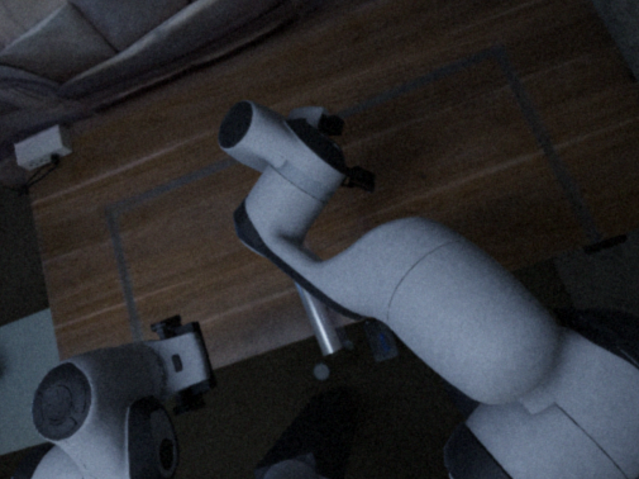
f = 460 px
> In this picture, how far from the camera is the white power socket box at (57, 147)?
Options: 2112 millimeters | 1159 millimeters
1159 millimeters
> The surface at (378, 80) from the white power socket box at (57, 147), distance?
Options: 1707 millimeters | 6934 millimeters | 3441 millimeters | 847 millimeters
847 millimeters
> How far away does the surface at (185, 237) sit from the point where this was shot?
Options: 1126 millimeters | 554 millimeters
1126 millimeters
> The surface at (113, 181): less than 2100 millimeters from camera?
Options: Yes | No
Yes
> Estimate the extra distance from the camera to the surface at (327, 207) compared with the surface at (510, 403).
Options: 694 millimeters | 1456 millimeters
694 millimeters
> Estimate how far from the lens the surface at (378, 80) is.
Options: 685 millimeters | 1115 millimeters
1115 millimeters
